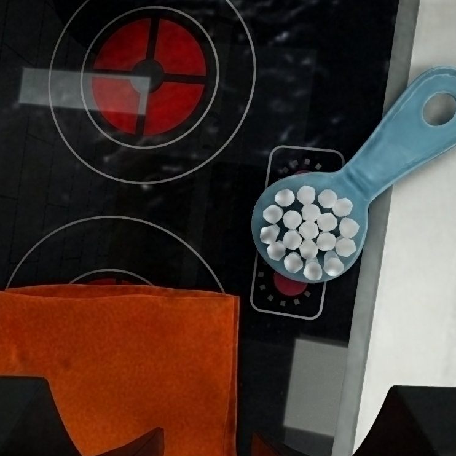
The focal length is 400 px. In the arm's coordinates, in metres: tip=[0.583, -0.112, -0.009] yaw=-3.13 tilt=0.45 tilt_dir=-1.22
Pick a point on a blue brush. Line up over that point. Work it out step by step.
Blue brush: at (309, 221)
Where the gripper would land: (210, 430)
Offset right in the image: about 0.034 m
Offset up in the image: about 0.081 m
Image right, in the arm's axes = (cos(yaw), sin(yaw)) = (cos(-3.13), sin(-3.13)) = (-1.000, -0.012)
Image up, in the arm's axes = (-sin(yaw), cos(yaw)) = (0.012, -1.000)
Move = offset right * image right + offset up * image up = 0.034 * (-1.000, -0.012) + 0.081 * (0.012, -1.000) = (-0.033, -0.081) m
New position = tip + move = (0.583, -0.112) + (-0.033, -0.081) = (0.550, -0.193) m
Distance to move = sqrt((-0.033)^2 + (-0.081)^2) = 0.087 m
Lined up before the move (within 0.02 m)? 0.087 >= 0.02, so no
